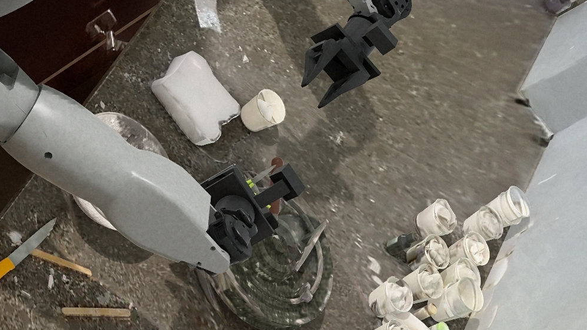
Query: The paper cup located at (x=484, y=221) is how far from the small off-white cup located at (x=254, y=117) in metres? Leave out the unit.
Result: 0.50
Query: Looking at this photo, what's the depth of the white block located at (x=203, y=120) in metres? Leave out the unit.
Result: 3.07
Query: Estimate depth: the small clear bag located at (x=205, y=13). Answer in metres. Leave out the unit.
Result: 3.21
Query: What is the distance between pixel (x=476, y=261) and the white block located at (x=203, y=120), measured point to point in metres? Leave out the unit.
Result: 0.58
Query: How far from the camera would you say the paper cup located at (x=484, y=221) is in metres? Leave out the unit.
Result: 3.43
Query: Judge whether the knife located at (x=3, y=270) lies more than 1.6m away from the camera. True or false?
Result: true
